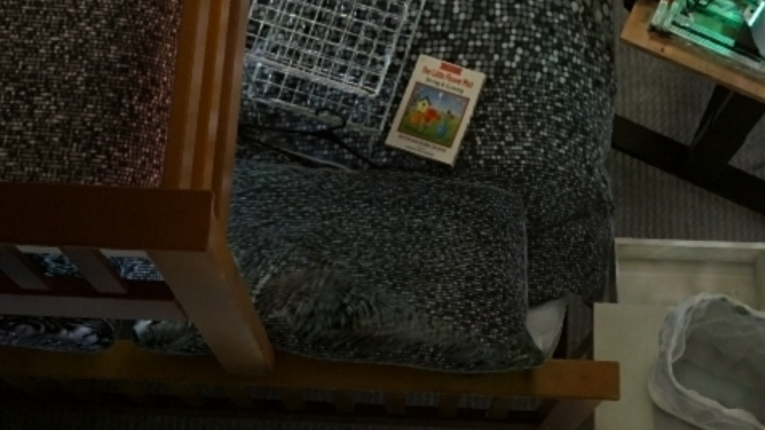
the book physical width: 0.14m
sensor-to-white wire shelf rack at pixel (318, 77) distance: 2.18m
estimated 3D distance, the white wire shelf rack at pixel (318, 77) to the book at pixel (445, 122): 0.40m
